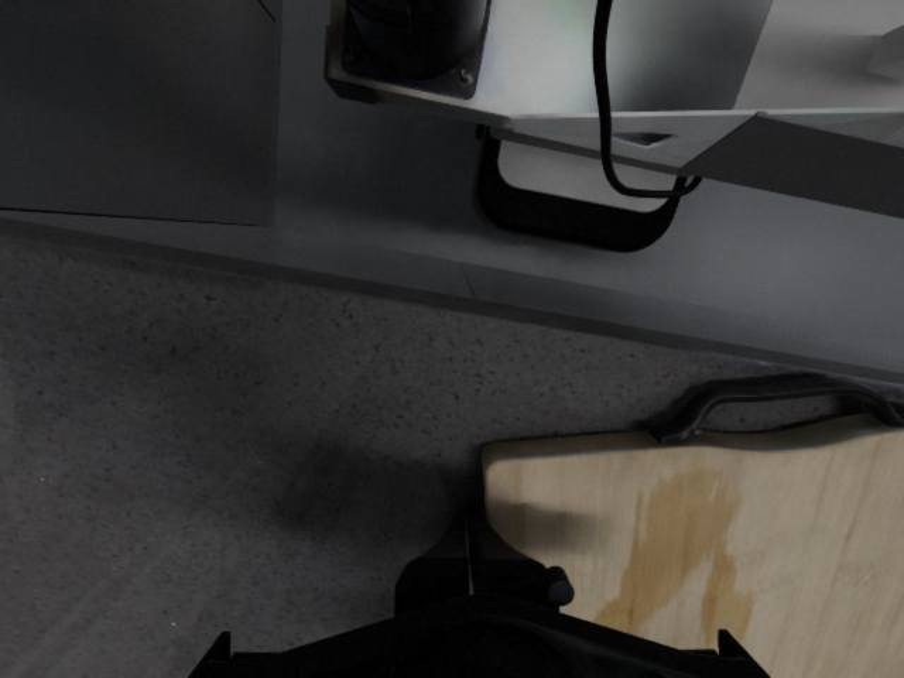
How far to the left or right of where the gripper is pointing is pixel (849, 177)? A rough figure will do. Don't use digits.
Right twenty-five centimetres.
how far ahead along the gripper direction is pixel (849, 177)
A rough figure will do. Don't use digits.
Four centimetres.
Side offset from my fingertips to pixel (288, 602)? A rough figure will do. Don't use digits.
Left ten centimetres.
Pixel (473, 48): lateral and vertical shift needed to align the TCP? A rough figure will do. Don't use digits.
Right one centimetre, then up twenty-seven centimetres.
